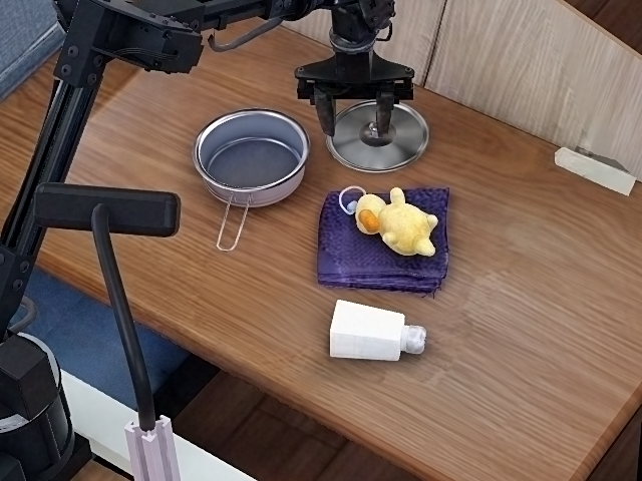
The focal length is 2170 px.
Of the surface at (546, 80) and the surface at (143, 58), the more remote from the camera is the surface at (546, 80).
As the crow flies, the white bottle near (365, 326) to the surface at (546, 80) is 28 centimetres.
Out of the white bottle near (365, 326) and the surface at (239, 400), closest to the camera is the white bottle near (365, 326).
